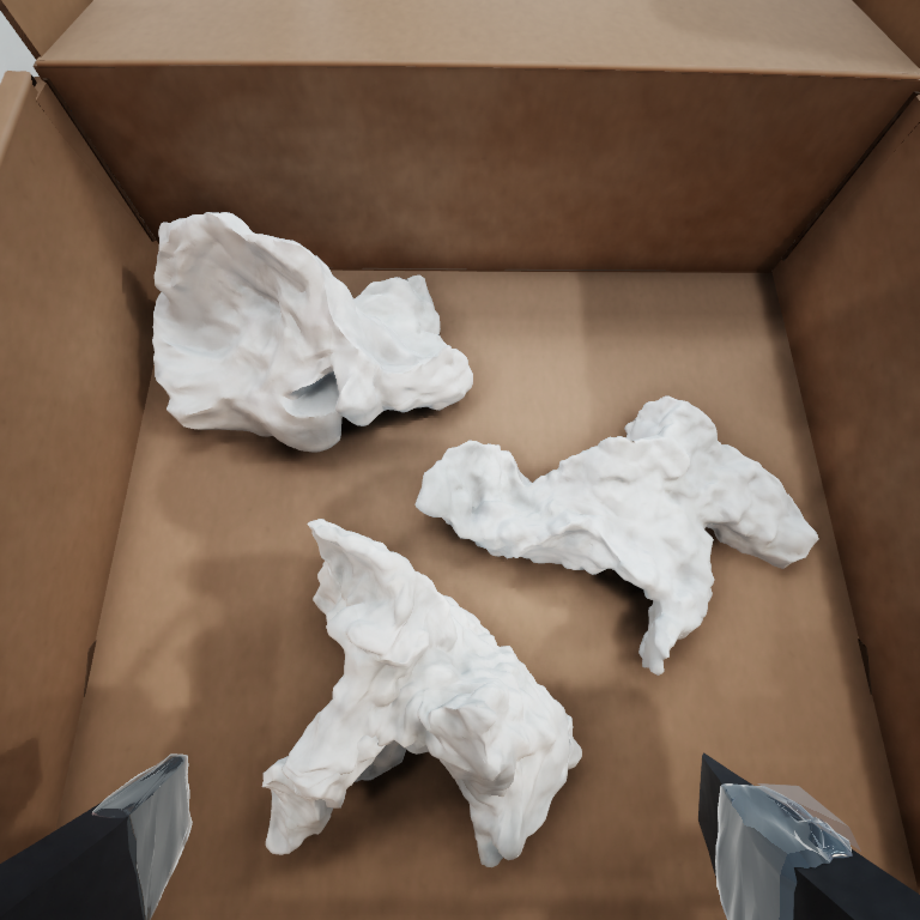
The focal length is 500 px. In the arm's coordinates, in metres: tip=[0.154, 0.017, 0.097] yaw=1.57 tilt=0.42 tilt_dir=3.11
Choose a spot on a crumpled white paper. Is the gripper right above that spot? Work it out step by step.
Crumpled white paper: pixel (507, 764)
Going straight down, the gripper lands at: (443, 763)
Offset right in the picture ≈ 0.011 m
Offset up in the picture ≈ 0.001 m
Picture right, in the arm's axes = (cos(yaw), sin(yaw)) = (cos(1.57), sin(1.57)) = (0.001, 1.000)
Picture up, in the arm's axes = (-sin(yaw), cos(yaw)) = (-1.000, 0.001)
Move = offset right * picture right + offset up * picture up = 0.011 * (0.001, 1.000) + 0.001 * (-1.000, 0.001) = (-0.001, 0.011) m
Target = tip + move = (0.154, 0.017) + (-0.001, 0.011) = (0.153, 0.028) m
Length of the move = sqrt((-0.001)^2 + 0.011^2) = 0.011 m
Lined up (within 0.02 m)? 0.011 < 0.02, so yes
